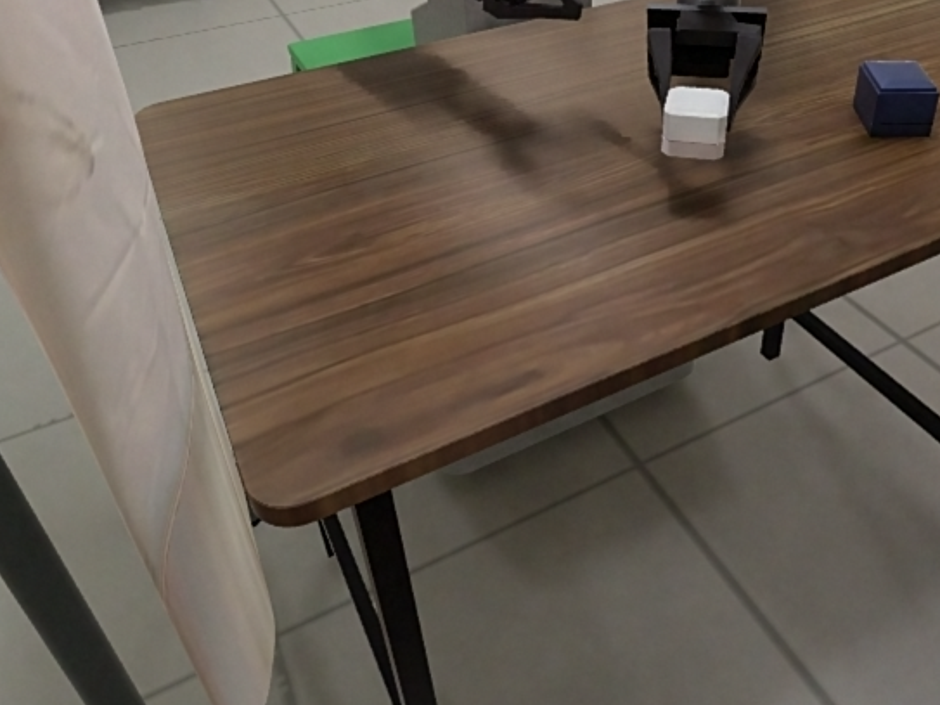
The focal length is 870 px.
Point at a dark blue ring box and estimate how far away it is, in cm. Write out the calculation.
Pixel: (878, 101)
Edges: (853, 99), (937, 99)
Size in the image = 937 - 853 = 84 px
Actual size: about 8.5 cm
Depth = focal length * actual size / size in the image = 870 * 8.5 / 84 = 88.0 cm
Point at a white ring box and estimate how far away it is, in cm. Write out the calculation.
Pixel: (701, 123)
Edges: (691, 157), (697, 88)
Size in the image = sqrt((697 - 691)^2 + (157 - 88)^2) = 69 px
Actual size: about 5.8 cm
Depth = focal length * actual size / size in the image = 870 * 5.8 / 69 = 73.1 cm
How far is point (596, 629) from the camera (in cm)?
120.5
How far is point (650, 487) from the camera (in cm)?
140.2
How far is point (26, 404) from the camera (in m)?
1.580
